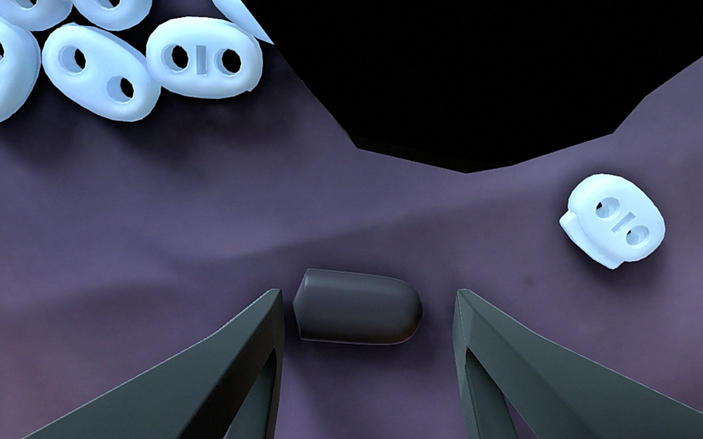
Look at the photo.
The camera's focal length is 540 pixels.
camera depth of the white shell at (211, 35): 103mm
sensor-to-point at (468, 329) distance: 115mm
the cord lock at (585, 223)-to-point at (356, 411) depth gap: 26mm
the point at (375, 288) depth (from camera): 121mm
